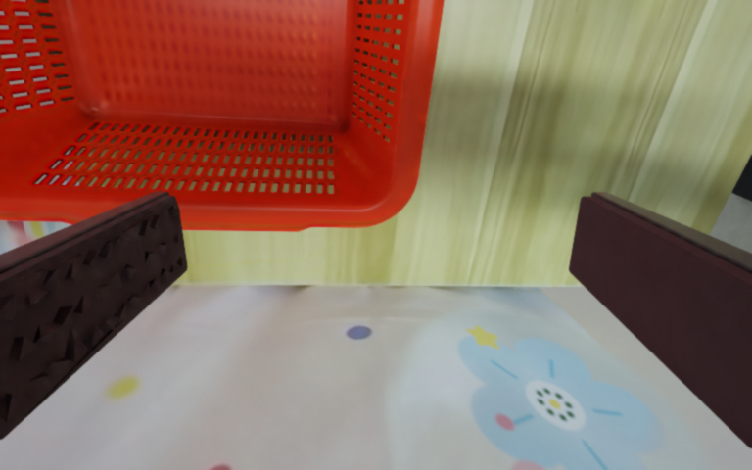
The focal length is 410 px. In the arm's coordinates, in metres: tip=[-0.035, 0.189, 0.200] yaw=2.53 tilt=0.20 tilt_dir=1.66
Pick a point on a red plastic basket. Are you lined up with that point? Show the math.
Red plastic basket: pixel (237, 85)
Spot straight below the gripper: (341, 84)
Gap right in the picture ≈ -0.078 m
Gap up in the picture ≈ 0.001 m
Picture right, in the arm's axes = (cos(yaw), sin(yaw)) = (cos(2.53), sin(2.53)) = (-0.819, 0.574)
Picture up, in the arm's axes = (-sin(yaw), cos(yaw)) = (-0.574, -0.819)
Move = gap right × picture right + gap up × picture up = -0.078 × (-0.819, 0.574) + 0.001 × (-0.574, -0.819) = (0.063, -0.046) m
Goal = tip + move = (-0.035, 0.189) + (0.063, -0.046) = (0.028, 0.143) m
Length of the move = √(0.063² + (-0.046)²) = 0.078 m
Lined up (within 0.02 m)? 0.078 ≥ 0.02, so no
